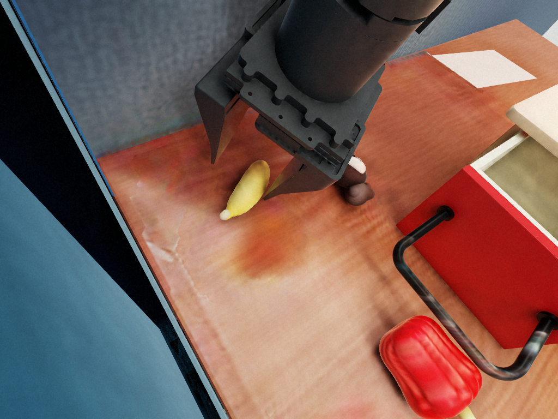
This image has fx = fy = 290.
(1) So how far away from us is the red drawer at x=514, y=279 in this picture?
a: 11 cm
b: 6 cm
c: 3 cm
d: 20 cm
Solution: d: 20 cm
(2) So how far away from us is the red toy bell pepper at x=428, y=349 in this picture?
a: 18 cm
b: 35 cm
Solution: a: 18 cm
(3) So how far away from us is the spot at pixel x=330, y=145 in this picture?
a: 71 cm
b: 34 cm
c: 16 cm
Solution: c: 16 cm
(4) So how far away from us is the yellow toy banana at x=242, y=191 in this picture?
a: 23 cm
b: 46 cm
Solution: a: 23 cm
